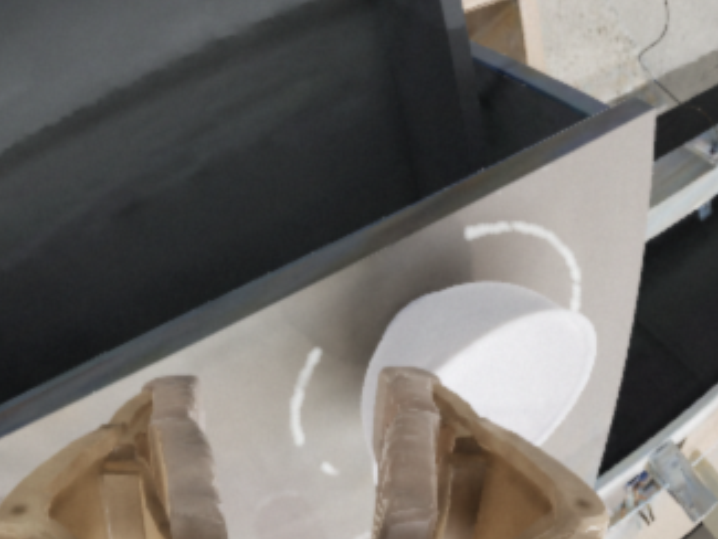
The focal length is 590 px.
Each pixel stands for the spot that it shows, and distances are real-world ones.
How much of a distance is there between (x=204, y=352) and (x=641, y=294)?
108.0 centimetres

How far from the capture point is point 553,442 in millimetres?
490

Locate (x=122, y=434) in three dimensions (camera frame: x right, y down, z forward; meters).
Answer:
(-0.047, 0.033, 0.108)

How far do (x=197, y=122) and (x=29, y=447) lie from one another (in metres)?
0.28

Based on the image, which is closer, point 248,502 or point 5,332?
point 248,502

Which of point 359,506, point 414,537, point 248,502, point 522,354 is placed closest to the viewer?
point 414,537

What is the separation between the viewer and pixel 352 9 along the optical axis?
1.446 ft

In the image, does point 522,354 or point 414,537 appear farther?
point 522,354

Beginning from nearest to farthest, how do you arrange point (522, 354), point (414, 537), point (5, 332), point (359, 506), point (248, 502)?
point (414, 537), point (522, 354), point (248, 502), point (359, 506), point (5, 332)

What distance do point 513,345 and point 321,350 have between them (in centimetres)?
10.9

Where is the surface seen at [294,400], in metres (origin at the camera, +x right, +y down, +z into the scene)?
(-0.033, 0.070, 0.305)

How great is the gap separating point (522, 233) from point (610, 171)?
6.8 centimetres

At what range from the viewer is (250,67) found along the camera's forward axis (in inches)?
16.99

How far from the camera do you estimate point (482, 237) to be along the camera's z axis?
297mm

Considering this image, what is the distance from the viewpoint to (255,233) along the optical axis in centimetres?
51.8

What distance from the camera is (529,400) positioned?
317mm

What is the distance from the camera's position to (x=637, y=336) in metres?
1.05

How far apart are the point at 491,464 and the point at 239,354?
0.18m

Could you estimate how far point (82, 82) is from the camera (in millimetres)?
378

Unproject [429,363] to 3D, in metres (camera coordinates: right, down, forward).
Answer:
(0.029, 0.037, 0.233)

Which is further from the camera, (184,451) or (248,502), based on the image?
(248,502)

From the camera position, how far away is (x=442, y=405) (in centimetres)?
13.1

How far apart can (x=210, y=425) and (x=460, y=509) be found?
0.20 metres
